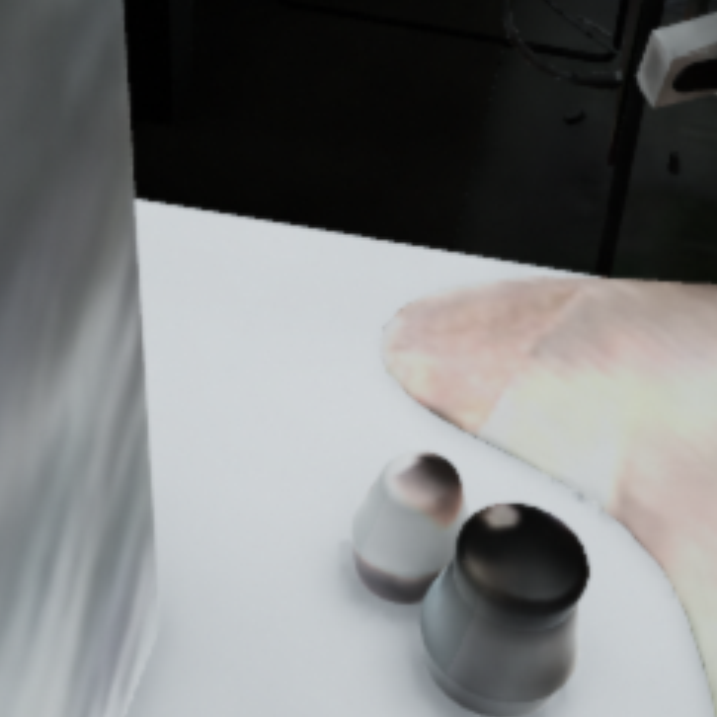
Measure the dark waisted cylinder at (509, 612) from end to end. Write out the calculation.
True size ≈ 7.6 cm
Edges: (462, 707), (556, 518)
Size in the image = sqrt((556 - 462)^2 + (707 - 518)^2) = 211 px
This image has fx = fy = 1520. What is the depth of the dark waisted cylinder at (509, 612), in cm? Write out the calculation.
Distance = focal length * true size / size in the image = 1520 * 7.6 / 211 = 54.7 cm
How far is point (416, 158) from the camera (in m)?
1.915
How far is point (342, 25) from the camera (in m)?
2.129
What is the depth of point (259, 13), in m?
2.127
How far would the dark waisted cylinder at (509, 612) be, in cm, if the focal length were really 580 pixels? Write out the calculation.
Distance = focal length * true size / size in the image = 580 * 7.6 / 211 = 20.9 cm
